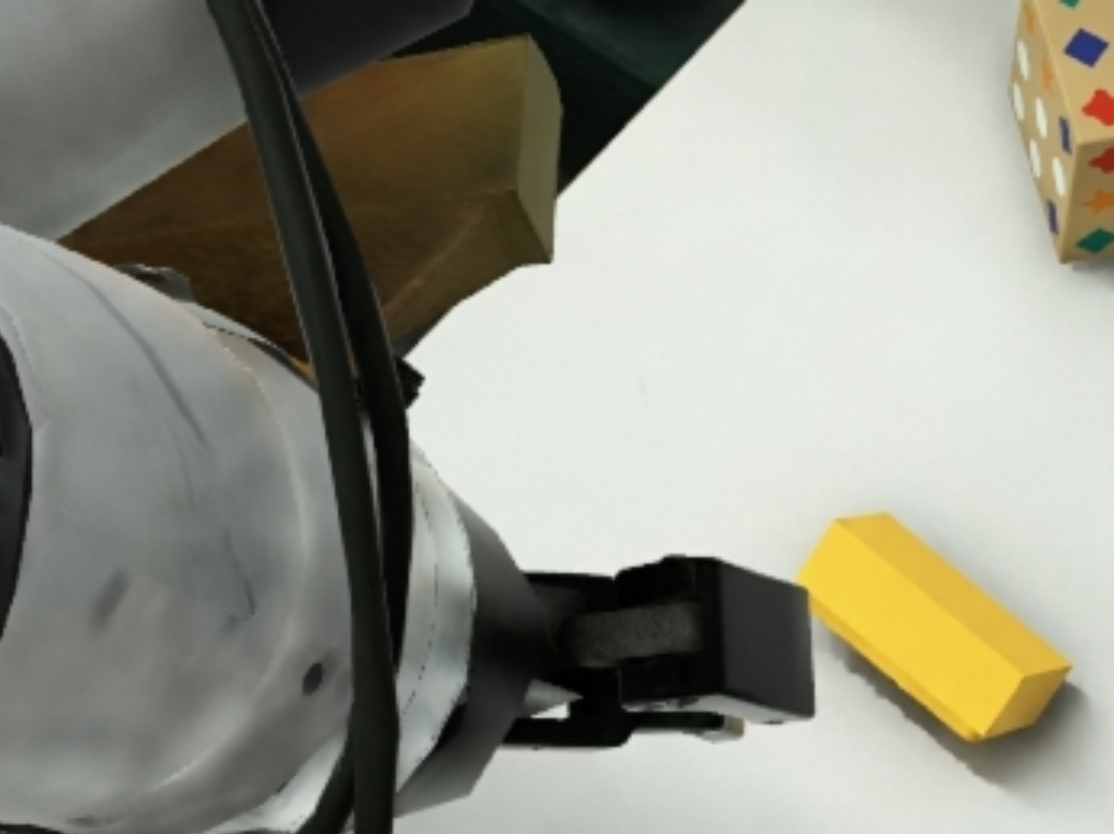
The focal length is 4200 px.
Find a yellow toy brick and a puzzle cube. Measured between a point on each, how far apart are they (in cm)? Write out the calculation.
Yellow toy brick: at (867, 597), depth ~ 104.8 cm
Puzzle cube: at (1099, 120), depth ~ 108.1 cm
Gap in the image plane ~ 13.7 cm
Depth gap = 108.1 - 104.8 = 3.3 cm
Straight-line distance = sqrt(gap in the image plane**2 + depth gap**2) = sqrt(13.7**2 + 3.3**2) = 14.1 cm
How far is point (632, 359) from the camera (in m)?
1.110
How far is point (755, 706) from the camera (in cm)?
81.4
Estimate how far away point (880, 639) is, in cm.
104.8
